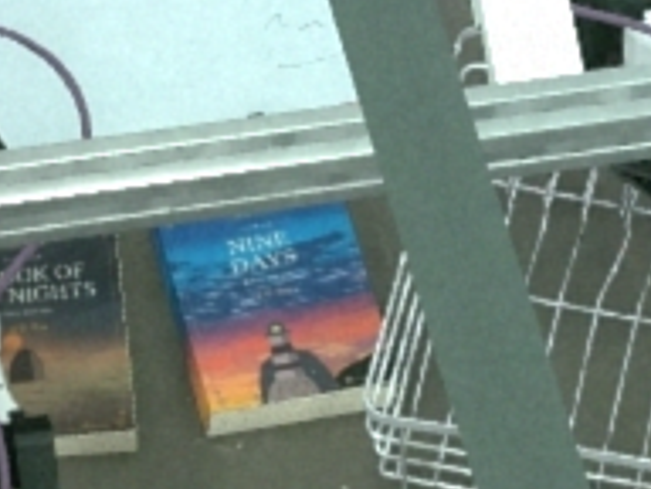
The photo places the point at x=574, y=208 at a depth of 4.54 m.
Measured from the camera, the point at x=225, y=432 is 4.39 m away.
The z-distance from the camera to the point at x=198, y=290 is 4.45 m.
